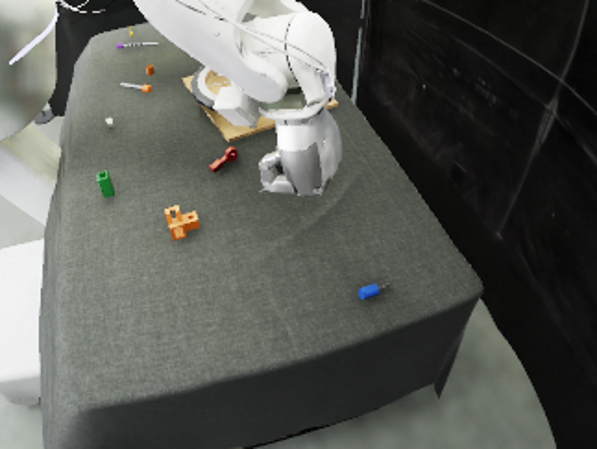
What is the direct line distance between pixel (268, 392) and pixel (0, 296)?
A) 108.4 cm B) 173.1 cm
A
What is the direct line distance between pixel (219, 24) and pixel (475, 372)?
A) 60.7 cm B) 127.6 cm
B
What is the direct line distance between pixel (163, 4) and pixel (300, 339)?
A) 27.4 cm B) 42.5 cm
B
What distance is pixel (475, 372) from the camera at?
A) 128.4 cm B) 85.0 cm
A
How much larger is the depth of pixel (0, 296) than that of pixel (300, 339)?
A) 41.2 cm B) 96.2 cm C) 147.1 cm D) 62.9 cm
D
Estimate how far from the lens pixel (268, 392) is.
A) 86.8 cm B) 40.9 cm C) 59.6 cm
C
